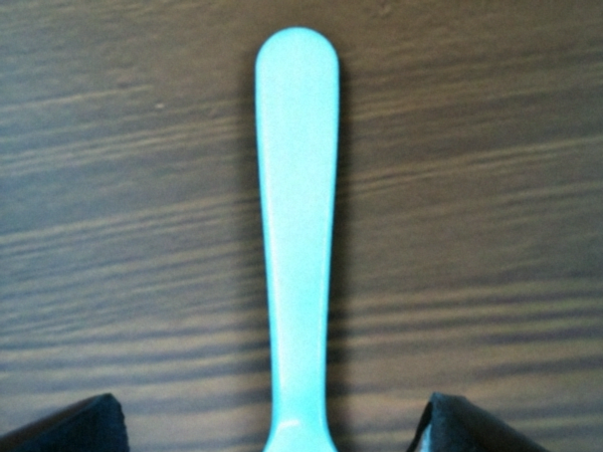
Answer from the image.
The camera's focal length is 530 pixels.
the light blue fork @ (312, 59) axial distance ahead of gripper ... 8.3 cm.
side offset from the gripper to the light blue fork @ (312, 59) ... 0.4 cm right.
gripper-frame offset to the spot at (101, 108) ... 5.3 cm left, then 3.9 cm up, then 8.4 cm forward.
